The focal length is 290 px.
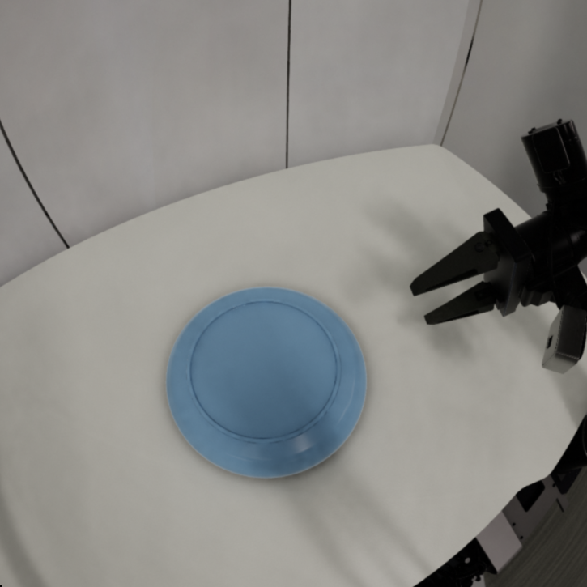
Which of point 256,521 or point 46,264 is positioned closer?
point 256,521

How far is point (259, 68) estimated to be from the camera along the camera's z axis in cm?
31.2

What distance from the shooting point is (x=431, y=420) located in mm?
239

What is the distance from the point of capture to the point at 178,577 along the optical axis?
14.8cm

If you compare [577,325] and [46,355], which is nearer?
[577,325]

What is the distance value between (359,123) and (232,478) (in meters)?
0.567

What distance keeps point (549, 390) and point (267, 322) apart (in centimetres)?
35.9

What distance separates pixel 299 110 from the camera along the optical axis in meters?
0.396

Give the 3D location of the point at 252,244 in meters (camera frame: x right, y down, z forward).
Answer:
(-0.053, -0.062, 0.363)

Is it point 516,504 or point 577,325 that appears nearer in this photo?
point 577,325

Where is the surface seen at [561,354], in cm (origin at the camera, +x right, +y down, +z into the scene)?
(18.6, 4.3, 13.5)

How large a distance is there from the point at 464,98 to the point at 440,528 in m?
1.027

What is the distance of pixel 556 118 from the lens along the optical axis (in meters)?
0.412

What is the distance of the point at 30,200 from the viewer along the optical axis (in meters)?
0.272

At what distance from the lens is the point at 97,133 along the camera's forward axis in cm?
27.2

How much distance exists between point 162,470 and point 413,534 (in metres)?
0.233

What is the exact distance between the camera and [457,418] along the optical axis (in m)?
0.239
